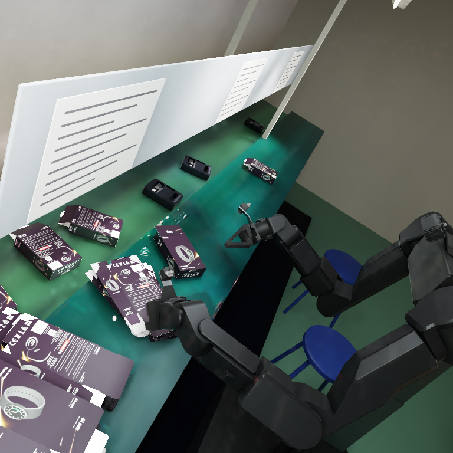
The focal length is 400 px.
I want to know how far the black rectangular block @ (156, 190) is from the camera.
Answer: 161cm
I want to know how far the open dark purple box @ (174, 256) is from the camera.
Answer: 126cm
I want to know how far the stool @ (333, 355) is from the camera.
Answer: 177cm
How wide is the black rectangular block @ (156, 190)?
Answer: 15cm
